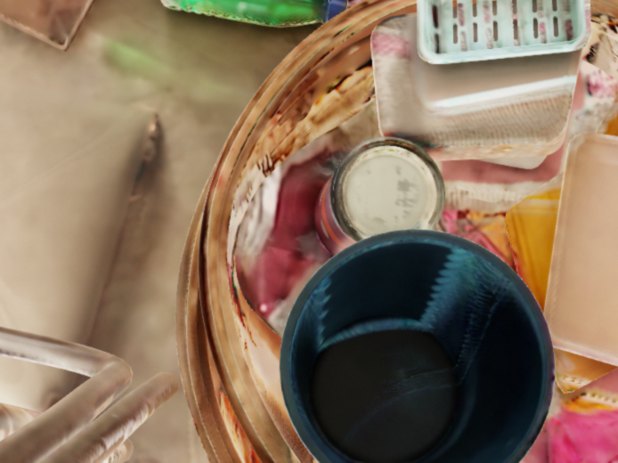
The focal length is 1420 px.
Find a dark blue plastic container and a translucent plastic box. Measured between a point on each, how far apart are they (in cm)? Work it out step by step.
Dark blue plastic container: at (472, 379), depth: about 117.7 cm
Translucent plastic box: at (613, 299), depth: about 114.2 cm
Difference across the image: about 13.1 cm
Depth difference = 117.7 - 114.2 = 3.5 cm
Distance = sqrt(difference across the image^2 + depth difference^2) = sqrt(13.1^2 + 3.5^2) = 13.6 cm
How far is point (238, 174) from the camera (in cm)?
116.0
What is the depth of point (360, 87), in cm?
131.5
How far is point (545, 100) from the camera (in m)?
1.138
